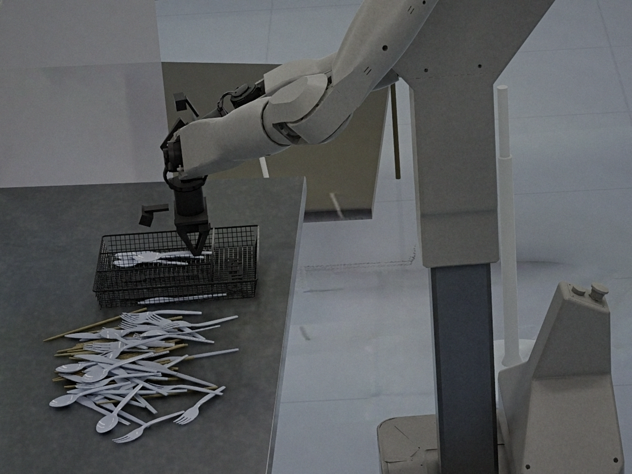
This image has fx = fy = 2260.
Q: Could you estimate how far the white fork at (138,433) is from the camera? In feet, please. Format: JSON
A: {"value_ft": 13.1}
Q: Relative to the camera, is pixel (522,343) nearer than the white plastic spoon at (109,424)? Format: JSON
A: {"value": false}
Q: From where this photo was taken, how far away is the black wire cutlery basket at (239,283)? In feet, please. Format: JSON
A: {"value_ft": 14.8}
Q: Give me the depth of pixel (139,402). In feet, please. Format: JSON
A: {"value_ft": 13.4}
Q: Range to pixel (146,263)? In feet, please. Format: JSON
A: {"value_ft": 15.2}
